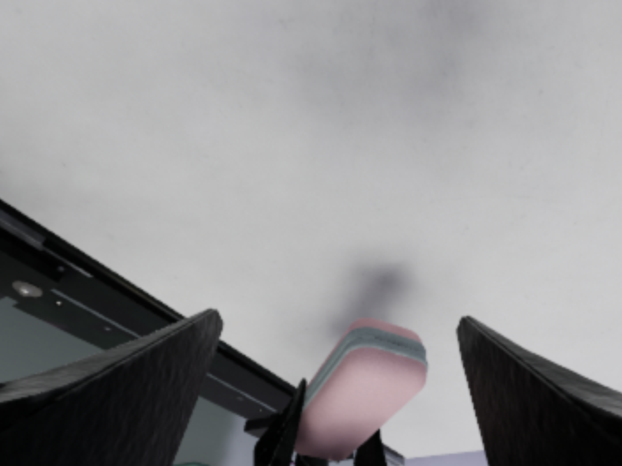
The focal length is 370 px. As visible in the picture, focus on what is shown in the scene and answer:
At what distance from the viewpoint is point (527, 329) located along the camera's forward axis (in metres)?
0.394

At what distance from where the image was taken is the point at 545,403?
0.243ft

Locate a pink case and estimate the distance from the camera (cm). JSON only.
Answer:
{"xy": [333, 405], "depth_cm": 29.3}

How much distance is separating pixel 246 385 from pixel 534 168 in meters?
0.512

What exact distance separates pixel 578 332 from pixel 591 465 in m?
0.430

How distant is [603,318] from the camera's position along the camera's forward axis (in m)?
0.364

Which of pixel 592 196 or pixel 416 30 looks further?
pixel 592 196

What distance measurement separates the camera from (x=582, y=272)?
1.047ft

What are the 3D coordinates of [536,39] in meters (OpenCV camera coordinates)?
(0.130, -0.111, 0.196)

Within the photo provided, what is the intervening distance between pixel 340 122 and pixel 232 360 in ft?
1.305

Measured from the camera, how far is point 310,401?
326 mm

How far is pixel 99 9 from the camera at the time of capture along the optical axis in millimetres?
227

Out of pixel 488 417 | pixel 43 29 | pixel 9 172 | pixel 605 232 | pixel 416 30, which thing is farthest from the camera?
pixel 9 172

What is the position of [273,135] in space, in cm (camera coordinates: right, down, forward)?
(-2.4, -6.9, 26.5)

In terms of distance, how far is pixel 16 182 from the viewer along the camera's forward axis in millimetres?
331

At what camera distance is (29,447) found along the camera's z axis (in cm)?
7.0

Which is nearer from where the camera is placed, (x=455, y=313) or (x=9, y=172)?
(x=9, y=172)

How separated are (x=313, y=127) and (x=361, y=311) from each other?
22.6cm
